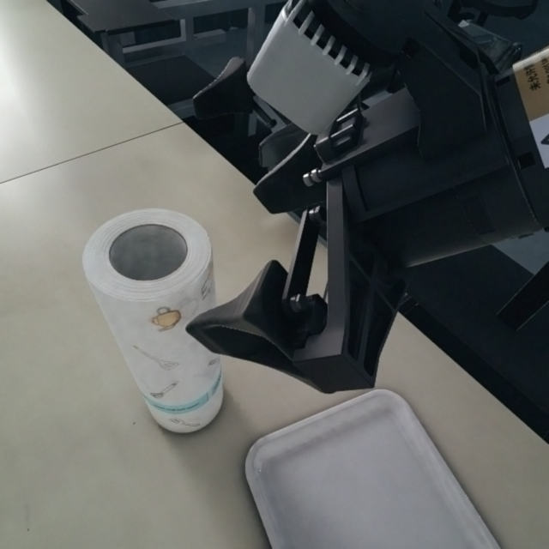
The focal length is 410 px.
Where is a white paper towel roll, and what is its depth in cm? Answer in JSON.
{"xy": [158, 286], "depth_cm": 24.2}
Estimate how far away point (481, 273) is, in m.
0.577
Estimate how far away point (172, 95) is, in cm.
145.8
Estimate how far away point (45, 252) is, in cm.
55.7
